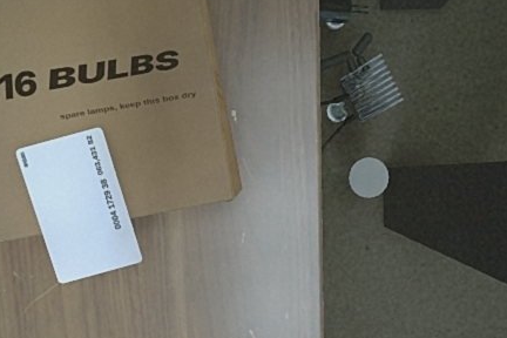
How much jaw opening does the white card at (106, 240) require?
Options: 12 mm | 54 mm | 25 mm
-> 54 mm
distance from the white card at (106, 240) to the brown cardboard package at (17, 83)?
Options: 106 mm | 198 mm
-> 106 mm
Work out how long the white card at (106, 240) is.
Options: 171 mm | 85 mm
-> 85 mm
